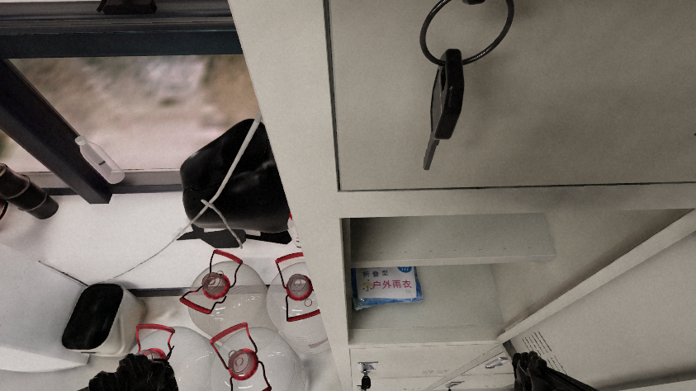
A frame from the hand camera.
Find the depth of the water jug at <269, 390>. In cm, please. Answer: Somewhere near 96.6 centimeters.
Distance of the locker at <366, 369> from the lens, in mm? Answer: Looks like 816 millimeters.
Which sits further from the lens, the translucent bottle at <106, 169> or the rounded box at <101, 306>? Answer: The rounded box.
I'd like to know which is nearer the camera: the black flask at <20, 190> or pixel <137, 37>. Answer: Pretty sure it's pixel <137, 37>.
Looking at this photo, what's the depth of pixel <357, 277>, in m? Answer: It's 0.625 meters away.
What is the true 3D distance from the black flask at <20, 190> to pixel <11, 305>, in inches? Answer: They're about 15.0 inches apart.
